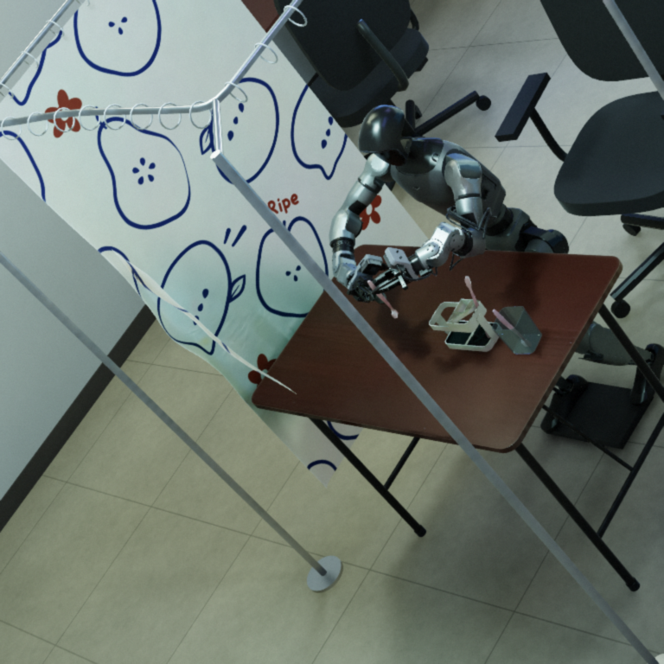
range to the white toothbrush holder seen at [456, 340]: 3.92 m.
range to the translucent cup seen at [522, 340]: 3.69 m.
range to the point at [630, 187]: 4.38 m.
range to the point at [424, 248]: 3.66 m.
range to the point at [532, 483]: 4.53 m.
range to the point at [571, 205]: 4.50 m.
range the translucent cup seen at [522, 340] to the white toothbrush holder seen at [456, 340]: 0.27 m.
the point at [445, 440] depth (from camera): 3.71 m.
